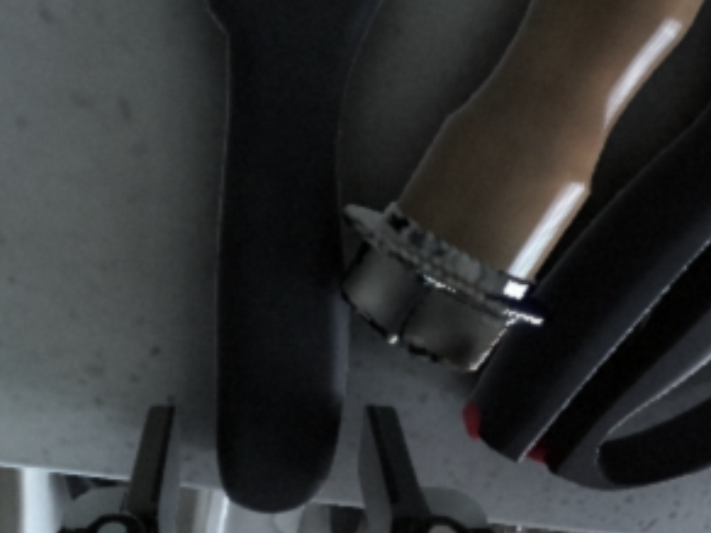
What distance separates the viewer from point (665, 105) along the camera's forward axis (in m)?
0.151

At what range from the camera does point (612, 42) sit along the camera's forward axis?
119mm

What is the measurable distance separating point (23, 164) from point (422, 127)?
0.083m

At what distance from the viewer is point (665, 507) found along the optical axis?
0.201 m

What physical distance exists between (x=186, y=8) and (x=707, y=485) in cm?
18.0

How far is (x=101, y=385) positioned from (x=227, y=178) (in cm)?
6.9

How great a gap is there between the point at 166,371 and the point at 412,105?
0.083 m

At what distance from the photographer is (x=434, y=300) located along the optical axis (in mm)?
123

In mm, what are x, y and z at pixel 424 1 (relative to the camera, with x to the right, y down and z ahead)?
(12, -49, 137)

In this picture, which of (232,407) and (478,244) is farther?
(232,407)

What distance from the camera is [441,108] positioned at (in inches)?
5.72

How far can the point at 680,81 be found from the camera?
150 millimetres

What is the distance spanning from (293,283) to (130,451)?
0.242 feet

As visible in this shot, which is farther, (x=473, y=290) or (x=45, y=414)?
(x=45, y=414)

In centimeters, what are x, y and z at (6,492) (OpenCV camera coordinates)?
(-19.6, 12.7, 35.5)

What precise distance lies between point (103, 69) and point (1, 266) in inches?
1.99

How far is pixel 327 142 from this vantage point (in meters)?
0.129

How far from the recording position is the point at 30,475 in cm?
30.8

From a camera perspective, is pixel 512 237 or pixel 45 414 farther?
pixel 45 414

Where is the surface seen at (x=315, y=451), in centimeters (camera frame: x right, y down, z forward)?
(-0.9, 4.2, 15.5)

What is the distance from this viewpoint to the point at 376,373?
17.1 cm
